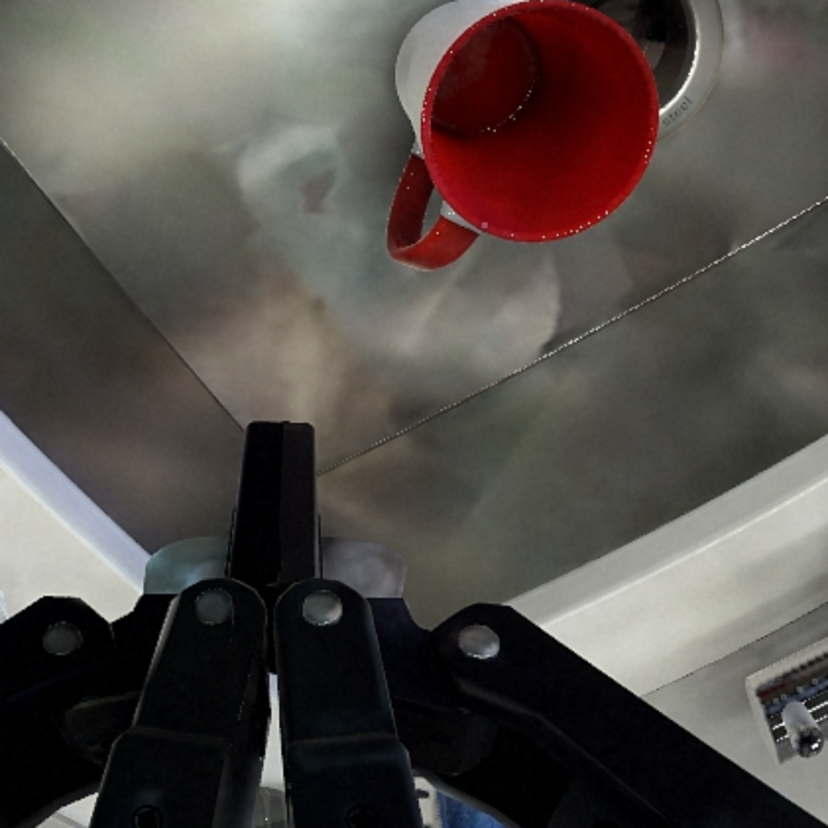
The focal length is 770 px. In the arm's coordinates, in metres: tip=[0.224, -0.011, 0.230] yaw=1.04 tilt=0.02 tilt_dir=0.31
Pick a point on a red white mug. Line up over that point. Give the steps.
Red white mug: pixel (514, 91)
Spot straight below the gripper: (291, 112)
Gap right in the picture: about 0.106 m
Gap up in the picture: about 0.013 m
Picture right, in the arm's axes = (cos(yaw), sin(yaw)) = (cos(1.04), sin(1.04)) = (0.506, 0.862)
Picture up, in the arm's axes = (-sin(yaw), cos(yaw)) = (-0.862, 0.506)
Move = gap right * picture right + gap up * picture up = 0.106 * (0.506, 0.862) + 0.013 * (-0.862, 0.506) = (0.042, 0.098) m
Target = tip + move = (0.224, -0.011) + (0.042, 0.098) = (0.266, 0.087) m
Distance to move = sqrt(0.042^2 + 0.098^2) = 0.107 m
Lined up before moving (within 0.02 m)? 0.107 >= 0.02, so no
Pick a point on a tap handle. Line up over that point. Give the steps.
Tap handle: pixel (805, 693)
Spot straight below the gripper: (291, 112)
Gap right in the picture: about 0.180 m
Gap up in the picture: about -0.127 m
Picture right, in the arm's axes = (cos(yaw), sin(yaw)) = (cos(1.04), sin(1.04)) = (0.506, 0.862)
Picture up, in the arm's axes = (-sin(yaw), cos(yaw)) = (-0.862, 0.506)
Move = gap right * picture right + gap up * picture up = 0.180 * (0.506, 0.862) + (-0.127) * (-0.862, 0.506) = (0.201, 0.091) m
Target = tip + move = (0.224, -0.011) + (0.201, 0.091) = (0.425, 0.080) m
Distance to move = sqrt(0.201^2 + 0.091^2) = 0.221 m
Lined up before moving (within 0.02 m)? 0.221 >= 0.02, so no
